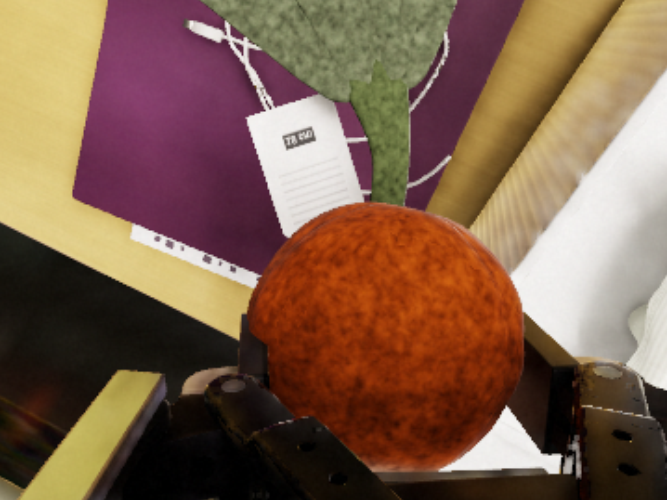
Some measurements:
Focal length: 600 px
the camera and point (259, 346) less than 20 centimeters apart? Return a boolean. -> true
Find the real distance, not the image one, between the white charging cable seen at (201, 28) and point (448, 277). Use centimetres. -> 30.4 centimeters
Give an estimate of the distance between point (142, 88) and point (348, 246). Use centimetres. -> 31.6 centimeters
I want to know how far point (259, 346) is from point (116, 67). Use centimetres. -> 32.9 centimeters
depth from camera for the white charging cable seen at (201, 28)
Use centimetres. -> 37.8 centimeters
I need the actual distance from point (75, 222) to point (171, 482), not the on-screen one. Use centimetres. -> 39.4 centimeters
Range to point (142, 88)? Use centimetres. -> 40.3 centimeters
